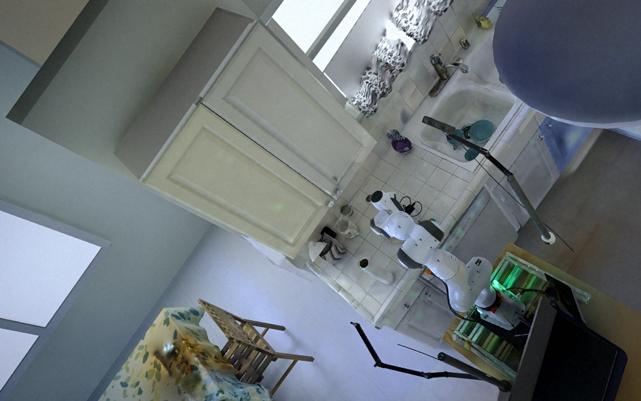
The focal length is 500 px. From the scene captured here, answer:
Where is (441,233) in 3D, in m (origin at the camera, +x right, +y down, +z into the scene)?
(0.483, 0.131, 2.011)

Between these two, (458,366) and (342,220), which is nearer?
(458,366)

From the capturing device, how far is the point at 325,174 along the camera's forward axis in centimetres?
233.7

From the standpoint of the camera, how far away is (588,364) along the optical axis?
196.1 cm

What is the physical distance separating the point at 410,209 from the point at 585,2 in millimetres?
1738

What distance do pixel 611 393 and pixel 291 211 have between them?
57.45 inches

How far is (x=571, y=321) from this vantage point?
6.733ft

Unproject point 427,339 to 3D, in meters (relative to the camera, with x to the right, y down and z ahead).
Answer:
(0.654, 0.849, 3.073)

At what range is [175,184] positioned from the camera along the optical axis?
1.86 meters

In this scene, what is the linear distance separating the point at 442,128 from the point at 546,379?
110.8 cm

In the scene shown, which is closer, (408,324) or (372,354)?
(372,354)

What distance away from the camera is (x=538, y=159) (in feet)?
9.63

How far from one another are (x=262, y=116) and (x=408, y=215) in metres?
0.73

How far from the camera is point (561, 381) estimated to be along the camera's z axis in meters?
1.99

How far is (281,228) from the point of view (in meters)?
2.30

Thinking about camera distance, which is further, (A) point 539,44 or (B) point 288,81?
(B) point 288,81

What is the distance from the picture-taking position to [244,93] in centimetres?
187.5

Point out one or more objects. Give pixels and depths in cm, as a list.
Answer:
- cabinet door [231,174]: 199.4 cm
- teal bowl [481,128]: 293.9 cm
